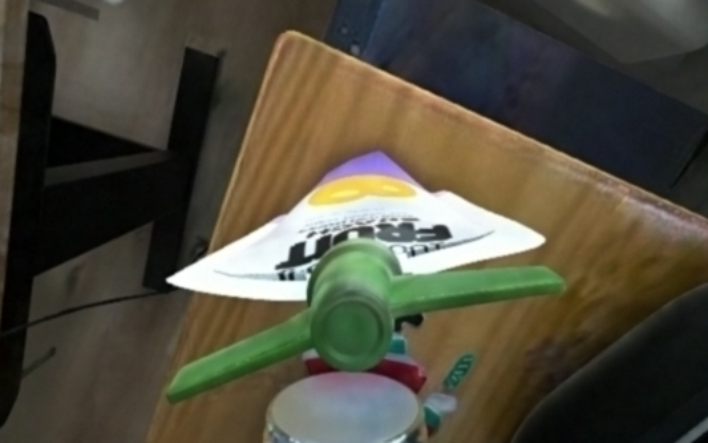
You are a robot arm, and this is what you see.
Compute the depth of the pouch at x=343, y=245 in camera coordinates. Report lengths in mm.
78 millimeters

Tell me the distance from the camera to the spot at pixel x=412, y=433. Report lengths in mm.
159 millimeters

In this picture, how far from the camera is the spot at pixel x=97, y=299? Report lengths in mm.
1243 millimeters

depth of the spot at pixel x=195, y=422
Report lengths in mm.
222 millimeters

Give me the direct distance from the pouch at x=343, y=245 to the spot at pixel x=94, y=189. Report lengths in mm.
736 millimeters

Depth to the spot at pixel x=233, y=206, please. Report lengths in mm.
195 millimeters

